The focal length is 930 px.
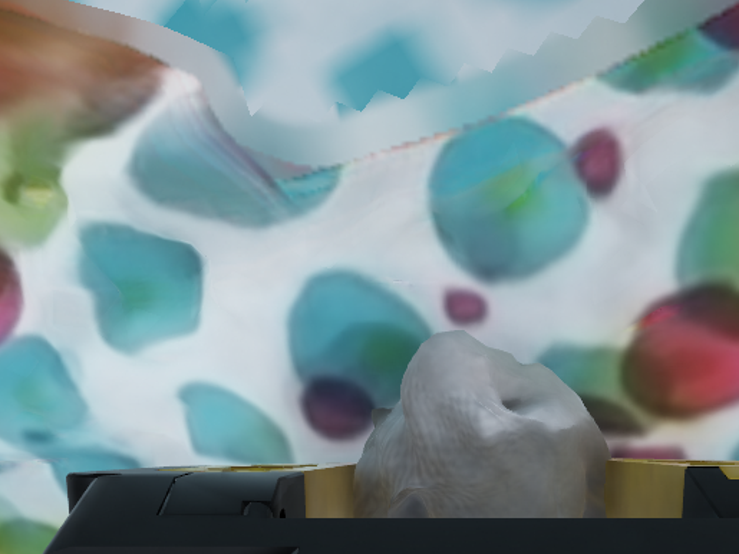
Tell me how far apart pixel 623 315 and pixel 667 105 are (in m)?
0.034

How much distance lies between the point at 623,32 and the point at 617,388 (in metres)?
0.058

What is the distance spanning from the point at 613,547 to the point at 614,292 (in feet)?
0.241

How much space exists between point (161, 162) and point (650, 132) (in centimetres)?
7.9

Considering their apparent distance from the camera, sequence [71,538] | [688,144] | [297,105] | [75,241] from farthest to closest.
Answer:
[75,241], [297,105], [688,144], [71,538]

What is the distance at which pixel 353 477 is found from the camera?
0.476 ft

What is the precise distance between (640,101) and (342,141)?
0.046 meters

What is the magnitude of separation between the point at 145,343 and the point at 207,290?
0.051 ft

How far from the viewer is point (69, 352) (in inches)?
6.94

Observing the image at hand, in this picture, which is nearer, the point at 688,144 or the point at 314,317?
the point at 688,144

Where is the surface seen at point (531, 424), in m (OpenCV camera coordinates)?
(0.022, 0.020, 0.126)

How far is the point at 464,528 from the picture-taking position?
79 millimetres

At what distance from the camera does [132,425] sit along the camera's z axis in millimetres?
185

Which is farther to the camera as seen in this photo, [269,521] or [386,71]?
[386,71]

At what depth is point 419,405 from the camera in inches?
5.19

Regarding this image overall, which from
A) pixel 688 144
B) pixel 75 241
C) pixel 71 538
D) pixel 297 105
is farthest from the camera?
pixel 75 241

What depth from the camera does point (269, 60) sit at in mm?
150

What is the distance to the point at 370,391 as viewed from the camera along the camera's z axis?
0.160 m

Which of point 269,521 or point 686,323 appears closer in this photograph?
point 269,521

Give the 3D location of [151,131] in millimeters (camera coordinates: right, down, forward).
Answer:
(-36, -24, 159)

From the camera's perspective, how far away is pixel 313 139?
14.9 cm

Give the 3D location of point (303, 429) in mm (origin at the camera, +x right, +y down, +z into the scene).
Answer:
(-12, 27, 168)

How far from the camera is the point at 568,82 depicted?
133mm
